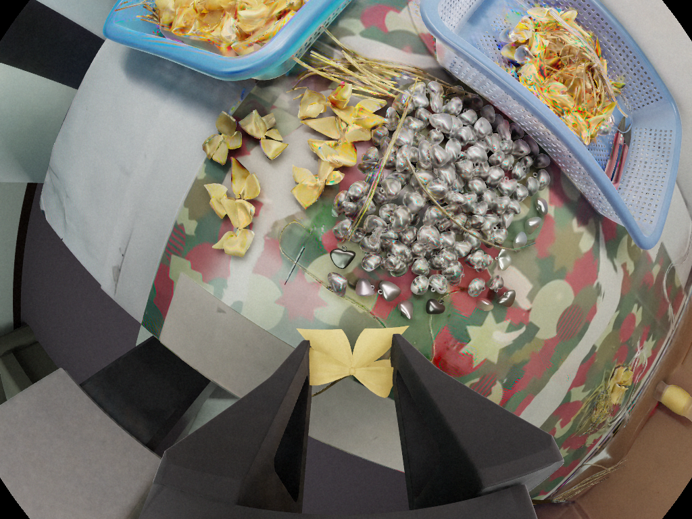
The depth of the small light blue basket at pixel [457, 45] is 0.12 m.
The depth of the yellow folded decoration at pixel [349, 157] is 0.19 m.
The depth of the pale grey strip at pixel [211, 342] is 0.22 m.
